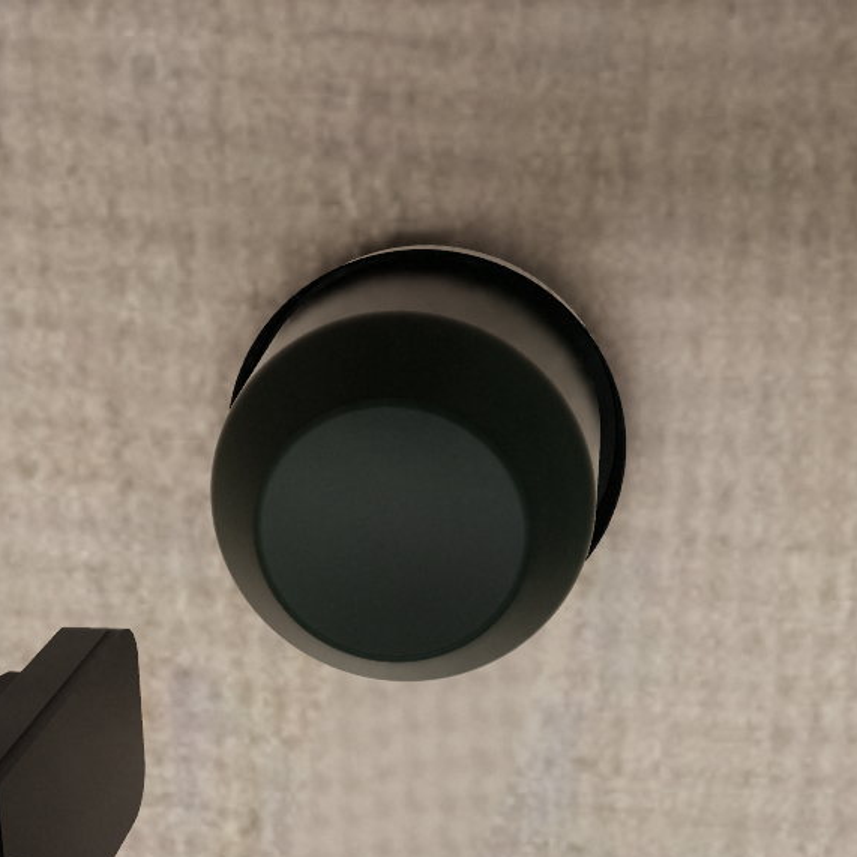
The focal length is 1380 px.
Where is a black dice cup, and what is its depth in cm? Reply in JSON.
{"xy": [353, 460], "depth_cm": 23.1}
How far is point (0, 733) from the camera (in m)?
0.120
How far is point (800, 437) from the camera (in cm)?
29.9
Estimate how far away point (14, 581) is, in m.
0.315
